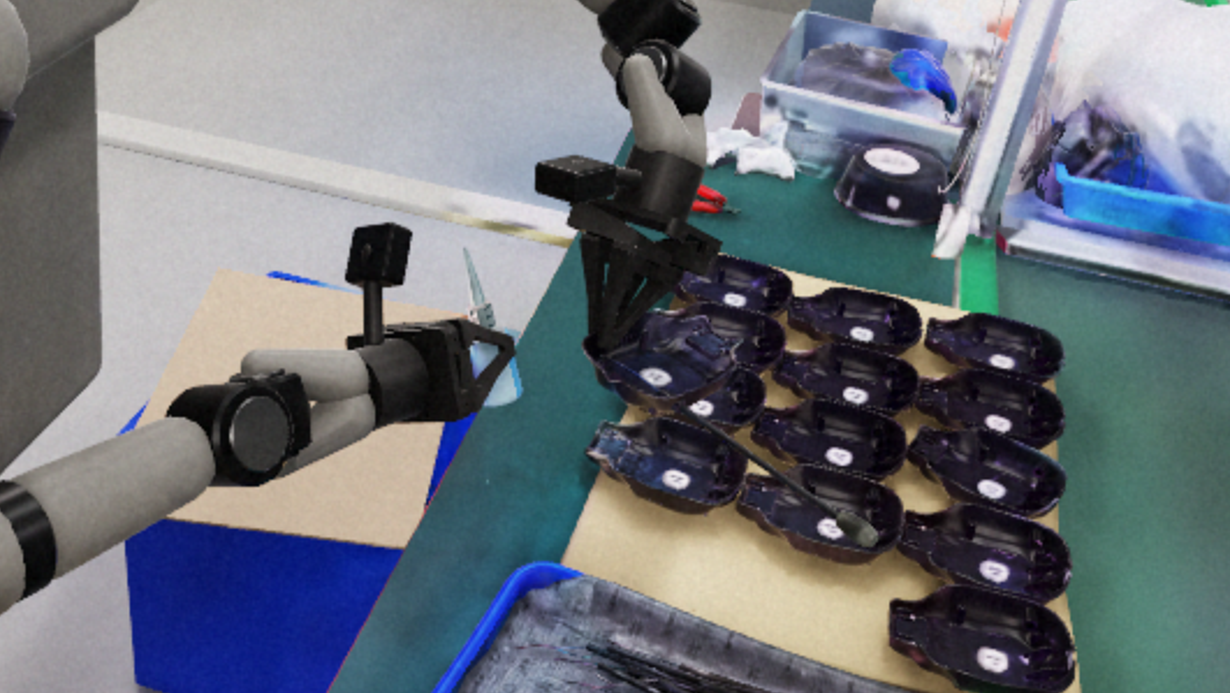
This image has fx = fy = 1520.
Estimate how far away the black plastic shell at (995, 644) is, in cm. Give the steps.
Actual size ≈ 12.9 cm
Edges: (887, 614), (1076, 667)
Size in pixels = √((1076 − 887)² + (667 − 614)²) = 196 px
Depth = focal length × actual size ÷ size in pixels = 1520 × 12.9 ÷ 196 = 100.0 cm
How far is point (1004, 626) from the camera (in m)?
1.088
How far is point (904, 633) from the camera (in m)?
1.058
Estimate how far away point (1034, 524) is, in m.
1.166
